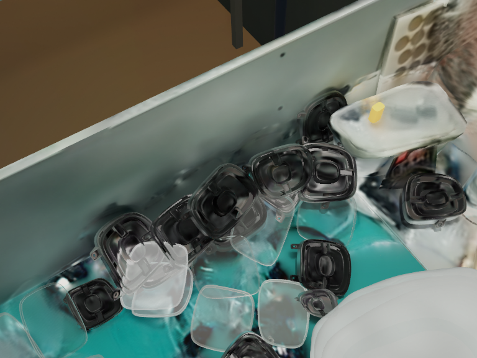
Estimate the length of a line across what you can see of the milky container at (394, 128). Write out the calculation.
Real span: about 25.6 cm
Opposite edges: (344, 148), (455, 106)
Span in pixels = sqrt((455 - 344)^2 + (148 - 106)^2) = 119 px
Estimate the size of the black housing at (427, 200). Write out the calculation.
Real span: about 12.7 cm
Opposite edges: (402, 200), (466, 200)
Span in pixels = 466 - 402 = 64 px
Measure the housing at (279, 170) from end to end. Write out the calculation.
Real span: about 12.9 cm
Opposite edges: (257, 188), (307, 149)
Span in pixels = sqrt((307 - 257)^2 + (188 - 149)^2) = 63 px
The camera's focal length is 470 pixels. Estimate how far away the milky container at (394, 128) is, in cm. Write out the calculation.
Depth = focal length * real span / span in pixels = 470 * 25.6 / 119 = 101.1 cm
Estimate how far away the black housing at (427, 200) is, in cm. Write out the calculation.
Depth = focal length * real span / span in pixels = 470 * 12.7 / 64 = 93.3 cm
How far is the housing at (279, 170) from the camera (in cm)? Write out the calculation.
Depth = focal length * real span / span in pixels = 470 * 12.9 / 63 = 96.2 cm
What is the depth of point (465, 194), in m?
0.989
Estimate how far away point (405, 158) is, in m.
1.003
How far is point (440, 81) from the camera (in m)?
1.078
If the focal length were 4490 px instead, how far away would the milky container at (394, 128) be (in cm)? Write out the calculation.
Depth = focal length * real span / span in pixels = 4490 * 25.6 / 119 = 965.9 cm
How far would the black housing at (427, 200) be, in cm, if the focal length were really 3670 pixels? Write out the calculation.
Depth = focal length * real span / span in pixels = 3670 * 12.7 / 64 = 728.3 cm
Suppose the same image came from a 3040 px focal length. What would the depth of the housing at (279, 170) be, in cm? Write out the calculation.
Depth = focal length * real span / span in pixels = 3040 * 12.9 / 63 = 622.5 cm
